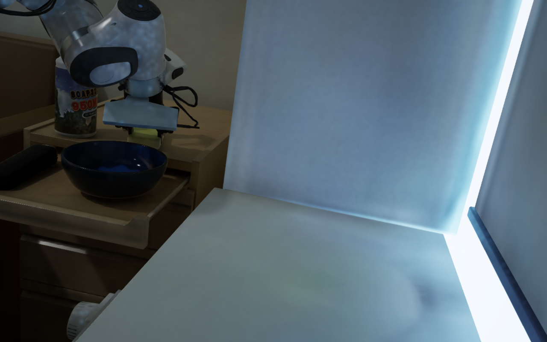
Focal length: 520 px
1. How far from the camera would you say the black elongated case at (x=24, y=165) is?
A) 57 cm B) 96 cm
B
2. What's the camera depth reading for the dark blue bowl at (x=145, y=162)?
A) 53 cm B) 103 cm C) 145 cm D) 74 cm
B
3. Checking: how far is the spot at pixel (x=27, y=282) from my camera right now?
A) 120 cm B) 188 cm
A
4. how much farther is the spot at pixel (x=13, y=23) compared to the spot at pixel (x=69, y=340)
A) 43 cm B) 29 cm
A
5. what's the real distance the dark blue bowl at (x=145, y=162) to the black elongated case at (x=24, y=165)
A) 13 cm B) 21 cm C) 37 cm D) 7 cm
B
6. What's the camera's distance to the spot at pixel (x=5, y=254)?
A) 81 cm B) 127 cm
B
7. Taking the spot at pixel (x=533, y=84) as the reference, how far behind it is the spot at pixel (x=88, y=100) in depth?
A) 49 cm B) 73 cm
A
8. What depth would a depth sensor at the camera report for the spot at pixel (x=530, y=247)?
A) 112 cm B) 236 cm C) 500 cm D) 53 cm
D
